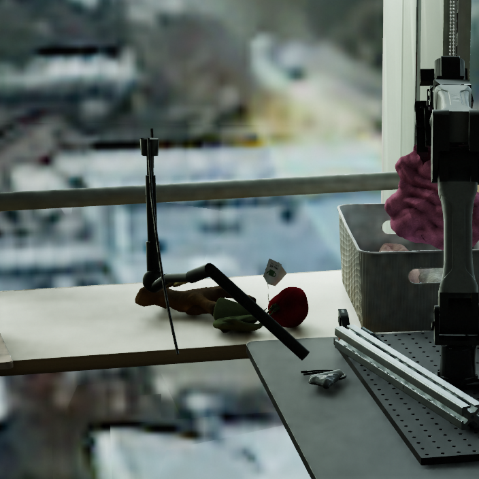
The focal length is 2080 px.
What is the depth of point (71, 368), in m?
3.751
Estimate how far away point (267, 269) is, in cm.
394.9
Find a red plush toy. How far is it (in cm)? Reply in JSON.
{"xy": [284, 312], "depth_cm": 390.4}
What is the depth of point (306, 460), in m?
3.235
